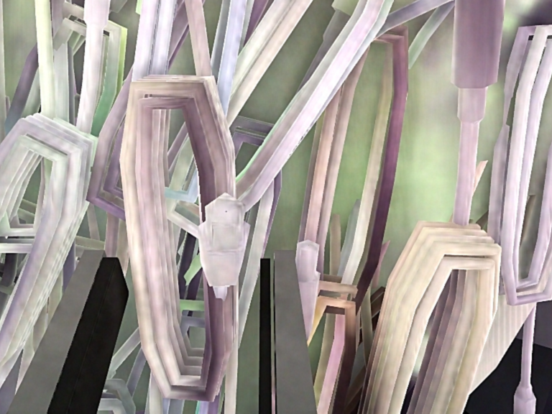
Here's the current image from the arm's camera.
(1) Estimate the distance from the camera to the point at (x=91, y=90).
A. 166 mm B. 98 mm
Solution: B.
(2) Estimate the distance from the camera to the point at (x=425, y=2).
A. 97 mm B. 61 mm C. 155 mm
Solution: A.
(3) Estimate the distance from the camera to the point at (x=62, y=212).
A. 99 mm B. 52 mm
Solution: A.
(4) Estimate the distance from the camera to the point at (x=456, y=14).
A. 50 mm B. 126 mm C. 79 mm
Solution: C.
(5) Estimate the distance from the camera to the point at (x=517, y=118).
A. 56 mm B. 80 mm C. 40 mm D. 114 mm
Solution: D.
